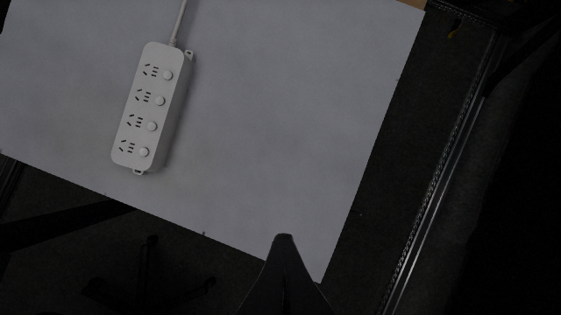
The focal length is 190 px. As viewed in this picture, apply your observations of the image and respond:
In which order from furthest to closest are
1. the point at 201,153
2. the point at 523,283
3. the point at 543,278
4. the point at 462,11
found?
1. the point at 462,11
2. the point at 523,283
3. the point at 543,278
4. the point at 201,153

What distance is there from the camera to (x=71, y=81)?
326mm

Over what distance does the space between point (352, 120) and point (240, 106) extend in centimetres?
19.6

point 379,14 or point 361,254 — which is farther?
point 361,254

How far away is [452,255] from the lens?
0.972 meters

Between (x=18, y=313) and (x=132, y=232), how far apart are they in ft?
2.417

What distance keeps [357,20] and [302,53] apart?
0.111 m

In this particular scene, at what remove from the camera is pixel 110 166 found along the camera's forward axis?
1.063 feet

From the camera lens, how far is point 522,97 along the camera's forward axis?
0.981 m

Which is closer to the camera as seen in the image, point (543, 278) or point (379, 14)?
point (379, 14)

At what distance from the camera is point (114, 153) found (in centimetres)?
29.3

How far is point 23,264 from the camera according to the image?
987mm

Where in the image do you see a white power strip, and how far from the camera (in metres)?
[159, 111], 0.294 metres

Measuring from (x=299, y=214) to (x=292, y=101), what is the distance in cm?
19.5

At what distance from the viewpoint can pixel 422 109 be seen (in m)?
0.984

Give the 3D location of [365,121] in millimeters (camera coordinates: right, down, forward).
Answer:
(148, -63, 322)

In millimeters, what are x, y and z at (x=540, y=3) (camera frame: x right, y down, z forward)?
(1138, -678, 818)

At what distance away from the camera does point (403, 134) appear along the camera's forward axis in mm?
983

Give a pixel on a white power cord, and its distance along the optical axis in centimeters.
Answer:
(175, 28), 30.5 centimeters
